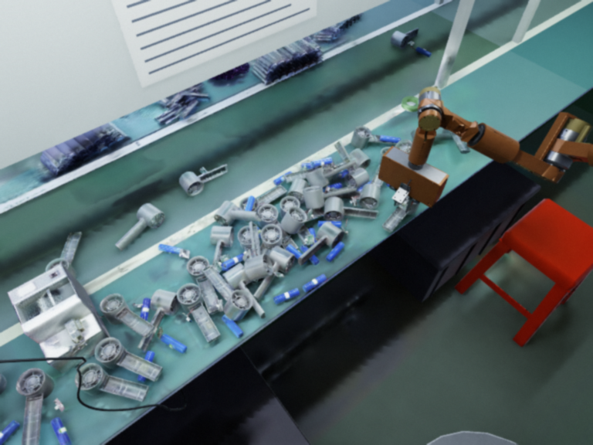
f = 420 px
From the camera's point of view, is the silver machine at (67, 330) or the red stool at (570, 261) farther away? the red stool
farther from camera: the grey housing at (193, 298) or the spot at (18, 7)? The grey housing at (193, 298), it's more distant.
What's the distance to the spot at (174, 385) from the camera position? 88.6 centimeters.
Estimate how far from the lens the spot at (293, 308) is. I'd estimate 179.9 centimeters.
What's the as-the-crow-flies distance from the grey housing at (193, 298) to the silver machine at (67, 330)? Estimated: 26.0 centimeters.
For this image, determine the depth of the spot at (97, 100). Somewhere near 73.0 centimeters.
